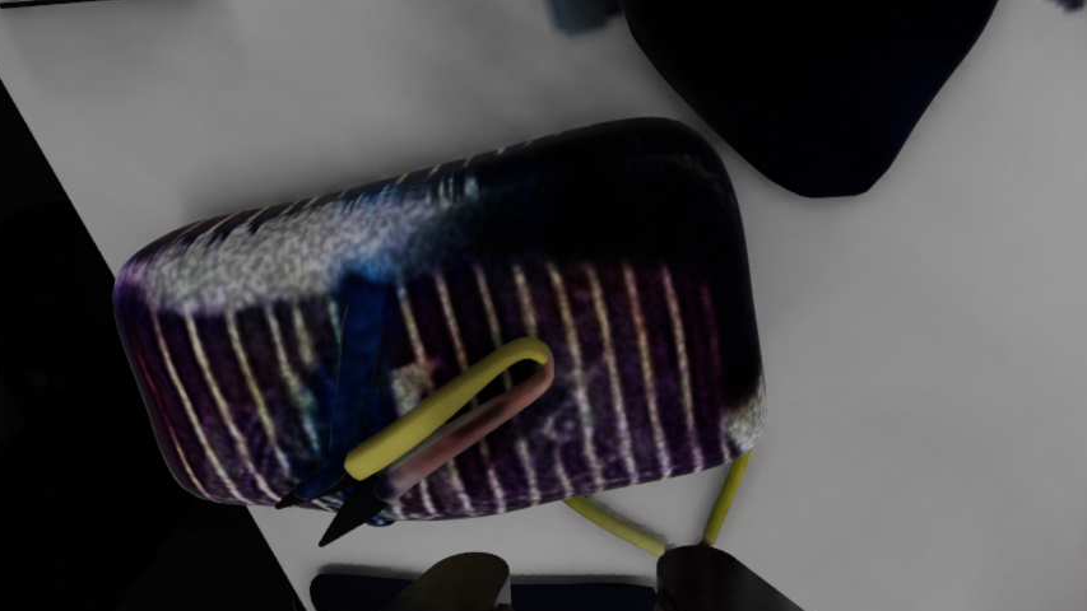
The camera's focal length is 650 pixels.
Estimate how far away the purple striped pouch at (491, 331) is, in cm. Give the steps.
True span ≈ 20.3 cm
Edge pixels: (146, 408), (750, 274)
Span in pixels = √((750 - 146)² + (408 - 274)²) = 619 px
Depth = focal length × true span / span in pixels = 650 × 20.3 / 619 = 21.3 cm
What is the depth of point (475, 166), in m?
0.218
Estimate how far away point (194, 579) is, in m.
1.350
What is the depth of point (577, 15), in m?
0.242
